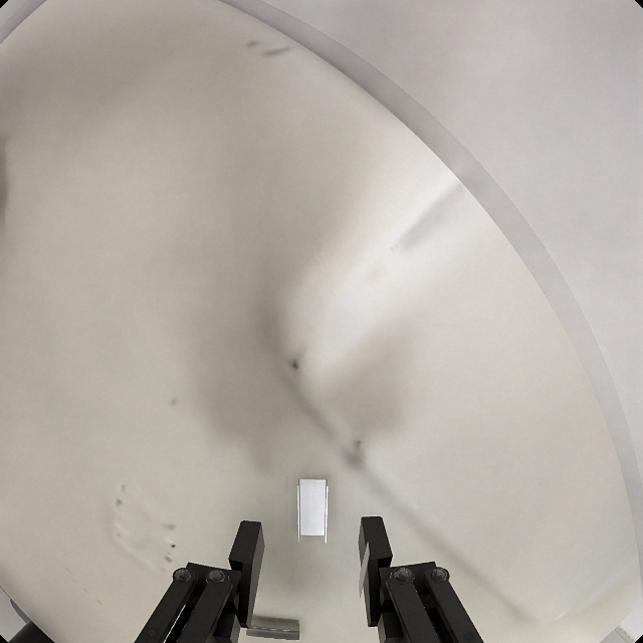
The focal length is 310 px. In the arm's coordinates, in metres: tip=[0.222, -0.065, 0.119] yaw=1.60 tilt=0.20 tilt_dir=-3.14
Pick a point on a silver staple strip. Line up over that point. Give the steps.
Silver staple strip: at (308, 523)
Where the gripper would land: (312, 498)
Error right in the picture ≈ -0.001 m
Error up in the picture ≈ -0.015 m
Picture right, in the arm's axes = (cos(yaw), sin(yaw)) = (cos(1.60), sin(1.60)) = (-0.029, 1.000)
Picture up, in the arm's axes = (-sin(yaw), cos(yaw)) = (-1.000, -0.029)
Move = error right × picture right + error up × picture up = -0.001 × (-0.029, 1.000) + (-0.015) × (-1.000, -0.029) = (0.015, -0.001) m
Target = tip + move = (0.222, -0.065) + (0.015, -0.001) = (0.237, -0.066) m
Distance to move = √(0.015² + (-0.001)²) = 0.015 m
Lined up to begin with (within 0.02 m)? 0.015 < 0.02, so yes
